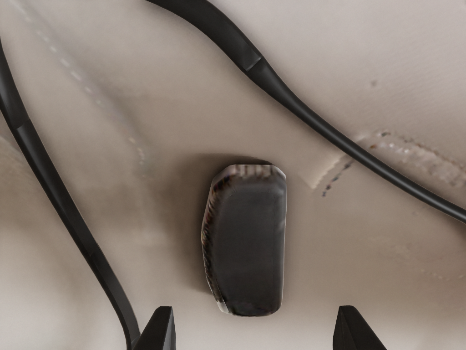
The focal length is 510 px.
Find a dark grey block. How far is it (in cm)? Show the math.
Pixel: (237, 266)
Edge pixels: (201, 238), (284, 242)
Apparent size = √((284 - 201)² + (242 - 238)²) = 83 px
Physical size ≈ 2.0 cm
Distance = focal length × physical size / apparent size = 510 × 2.0 / 83 = 12.3 cm
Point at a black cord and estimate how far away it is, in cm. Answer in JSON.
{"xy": [246, 56], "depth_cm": 8.6}
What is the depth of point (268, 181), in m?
0.11
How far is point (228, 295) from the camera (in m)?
0.13
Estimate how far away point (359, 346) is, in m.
0.09
